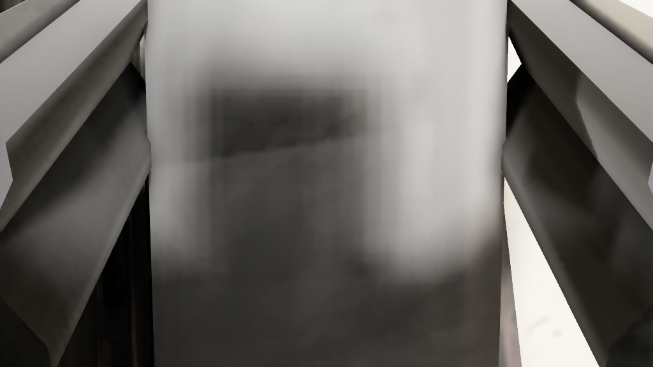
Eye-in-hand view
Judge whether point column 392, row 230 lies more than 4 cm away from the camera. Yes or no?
yes
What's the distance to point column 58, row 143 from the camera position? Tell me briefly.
About 7.1 cm.
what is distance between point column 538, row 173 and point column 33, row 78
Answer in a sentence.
It comes to 5.6 cm.
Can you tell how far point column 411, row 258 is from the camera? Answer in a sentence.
It's about 10.1 cm away.
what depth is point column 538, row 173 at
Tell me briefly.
8.6 cm, roughly.
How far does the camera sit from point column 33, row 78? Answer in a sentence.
I'd estimate 6.6 cm.
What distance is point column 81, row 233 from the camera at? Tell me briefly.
Somewhere near 7.4 cm.
